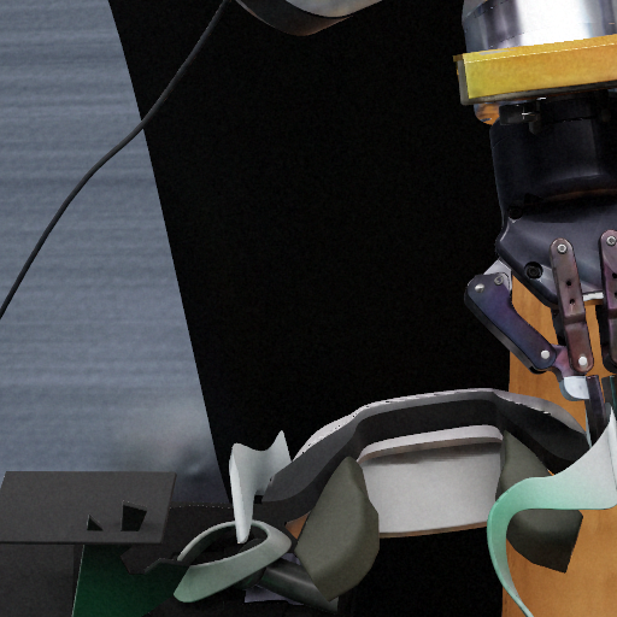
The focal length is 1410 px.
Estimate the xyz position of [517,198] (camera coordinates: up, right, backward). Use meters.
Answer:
(0.055, 0.105, -0.710)

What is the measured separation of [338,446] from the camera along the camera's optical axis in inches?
30.36

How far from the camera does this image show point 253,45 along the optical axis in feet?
3.985

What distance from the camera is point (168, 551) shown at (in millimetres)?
1016

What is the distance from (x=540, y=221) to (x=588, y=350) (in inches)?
2.77

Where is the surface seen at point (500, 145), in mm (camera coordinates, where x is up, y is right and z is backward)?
(83, 98, -720)

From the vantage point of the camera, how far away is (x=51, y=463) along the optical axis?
2208 millimetres

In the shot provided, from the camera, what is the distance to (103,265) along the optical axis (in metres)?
2.503

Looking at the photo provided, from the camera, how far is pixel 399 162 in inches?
51.68

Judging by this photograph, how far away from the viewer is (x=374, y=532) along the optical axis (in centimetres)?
76.6

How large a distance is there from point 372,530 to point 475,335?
0.735 metres

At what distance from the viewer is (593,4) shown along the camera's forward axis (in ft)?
2.308

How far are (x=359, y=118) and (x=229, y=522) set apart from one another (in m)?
0.438

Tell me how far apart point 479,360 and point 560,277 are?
2.655ft

